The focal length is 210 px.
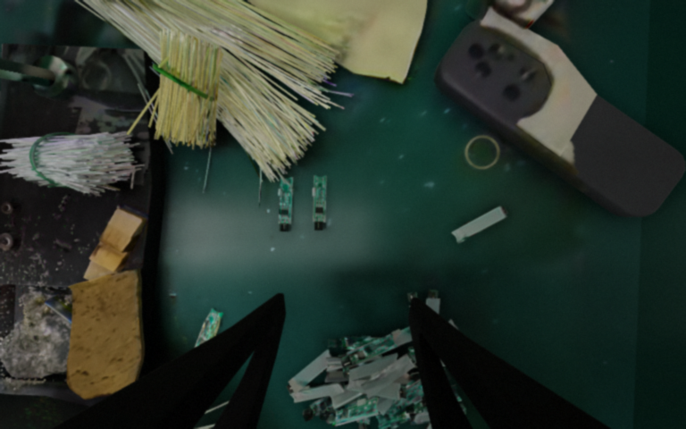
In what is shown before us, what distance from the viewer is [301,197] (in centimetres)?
14.3

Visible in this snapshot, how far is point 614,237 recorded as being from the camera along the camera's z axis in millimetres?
138

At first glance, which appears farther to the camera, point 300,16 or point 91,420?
point 300,16

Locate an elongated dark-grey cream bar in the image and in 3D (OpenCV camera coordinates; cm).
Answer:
[548, 95], at (12.3, -7.1, 12.6)

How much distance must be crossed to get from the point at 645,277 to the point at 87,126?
37.2 centimetres

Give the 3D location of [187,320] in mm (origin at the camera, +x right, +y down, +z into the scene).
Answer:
(-107, 73, 145)

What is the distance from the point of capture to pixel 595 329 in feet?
0.454

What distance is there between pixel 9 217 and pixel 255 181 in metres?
0.156

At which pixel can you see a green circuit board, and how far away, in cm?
[369, 409], 12.8 cm

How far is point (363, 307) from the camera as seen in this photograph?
14.2 cm

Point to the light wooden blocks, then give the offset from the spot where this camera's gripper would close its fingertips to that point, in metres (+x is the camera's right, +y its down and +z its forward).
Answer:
(121, 225), offset (-0.138, -0.038, 0.026)

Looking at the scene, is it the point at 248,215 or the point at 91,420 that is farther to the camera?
the point at 248,215

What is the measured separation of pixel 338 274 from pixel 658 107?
0.236m

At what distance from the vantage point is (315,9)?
129mm

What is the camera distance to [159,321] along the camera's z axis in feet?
0.477

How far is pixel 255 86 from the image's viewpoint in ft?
0.435

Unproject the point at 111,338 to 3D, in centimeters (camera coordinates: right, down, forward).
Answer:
(-13.8, 7.3, 12.6)

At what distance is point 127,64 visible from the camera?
134 mm

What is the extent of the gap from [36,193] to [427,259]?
0.256 metres
